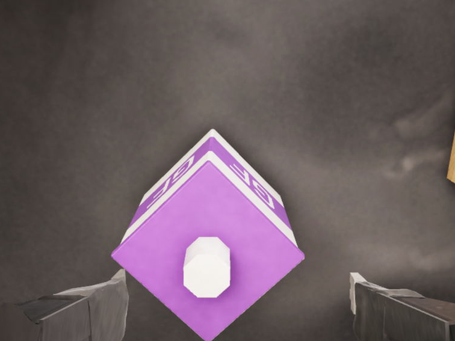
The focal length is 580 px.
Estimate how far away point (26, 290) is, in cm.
31.0
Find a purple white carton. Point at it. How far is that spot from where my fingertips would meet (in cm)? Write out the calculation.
Where the fingertips would meet: pixel (238, 310), depth ≈ 15.2 cm
Purple white carton: pixel (210, 276), depth ≈ 19.8 cm
Forward = object depth - fingertip depth = 19.8 - 15.2 = 4.6 cm
Right of the fingertips ≈ -0.9 cm
Down from the fingertips ≈ -0.3 cm
Distance = √(forward² + right² + down²) = √(4.6² + (-0.9)² + (-0.3)²) = 4.7 cm
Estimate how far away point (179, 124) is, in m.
0.29
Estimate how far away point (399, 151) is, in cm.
29.2
